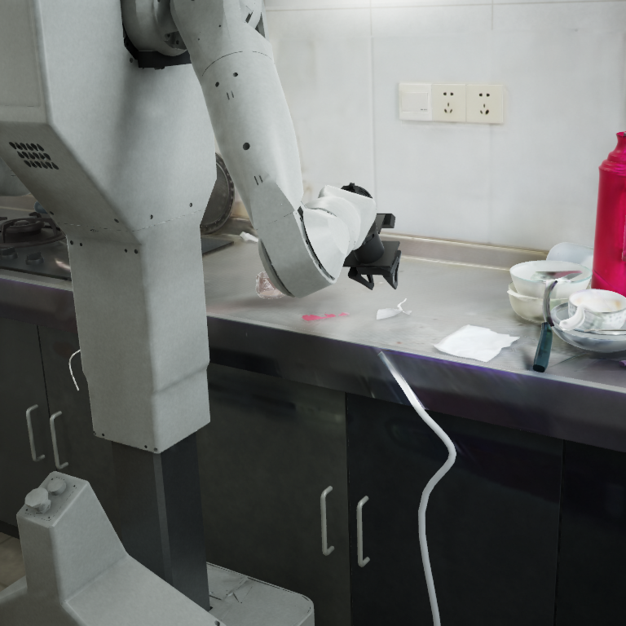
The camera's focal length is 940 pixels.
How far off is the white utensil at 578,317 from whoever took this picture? 1.67 metres.
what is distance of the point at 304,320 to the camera Depth: 1.90 metres.
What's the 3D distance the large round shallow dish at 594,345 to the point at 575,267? Best guess: 0.30 metres.
